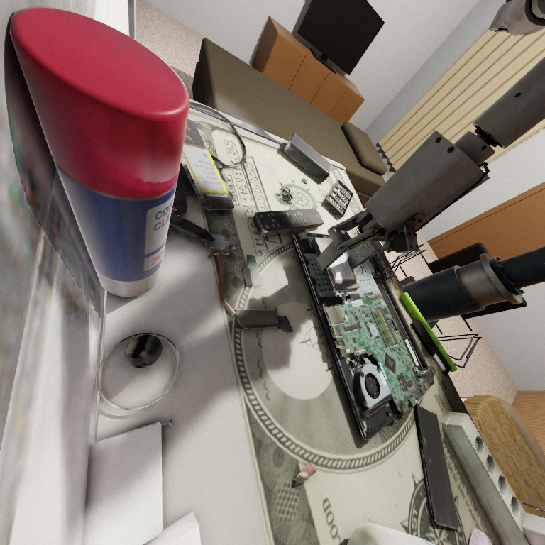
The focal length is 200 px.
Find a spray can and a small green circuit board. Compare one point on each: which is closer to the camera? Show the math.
Spray can: pixel (128, 169), depth ≈ 9.5 cm
Small green circuit board: pixel (250, 275), depth ≈ 31.4 cm
Comparison: 9.5 < 31.4
Closer: spray can
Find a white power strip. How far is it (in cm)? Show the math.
Position in the image: (472, 443)
Edge pixels: (473, 486), (502, 472)
Span in pixels = √((502 - 473)² + (486 - 472)²) = 32 px
Real span ≈ 5.9 cm
Distance from the camera = focal length × real span / span in pixels = 200 × 5.9 / 32 = 36.9 cm
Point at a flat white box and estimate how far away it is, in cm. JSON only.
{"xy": [123, 479], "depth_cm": 16.3}
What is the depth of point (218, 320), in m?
0.264
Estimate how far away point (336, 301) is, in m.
0.360
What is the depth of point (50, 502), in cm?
9.4
